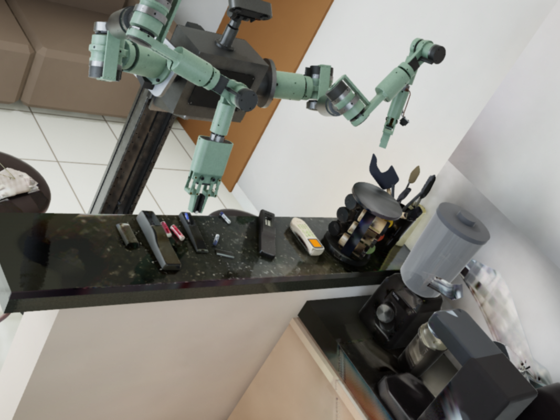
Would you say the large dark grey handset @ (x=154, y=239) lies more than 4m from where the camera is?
No
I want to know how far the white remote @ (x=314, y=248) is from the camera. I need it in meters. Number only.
2.14
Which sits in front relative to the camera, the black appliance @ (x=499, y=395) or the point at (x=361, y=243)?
black appliance @ (x=499, y=395)
